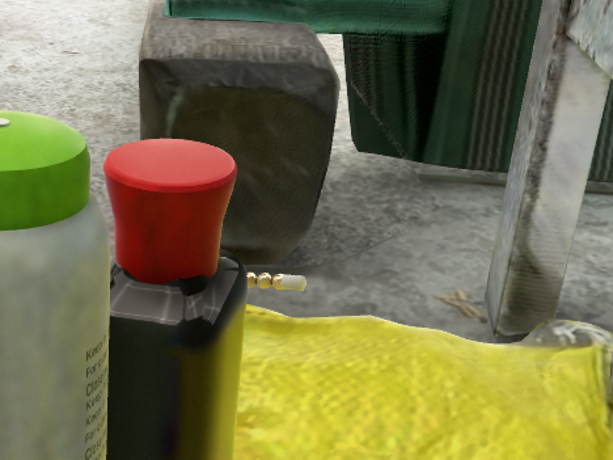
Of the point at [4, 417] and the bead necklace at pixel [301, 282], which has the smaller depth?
The point at [4, 417].
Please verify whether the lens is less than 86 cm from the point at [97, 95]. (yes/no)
Yes.
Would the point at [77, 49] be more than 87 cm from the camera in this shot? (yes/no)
No.
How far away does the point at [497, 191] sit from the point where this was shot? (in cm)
Roughly 52 cm.
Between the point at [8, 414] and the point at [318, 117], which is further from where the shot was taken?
The point at [318, 117].
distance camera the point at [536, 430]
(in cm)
Roughly 29 cm.
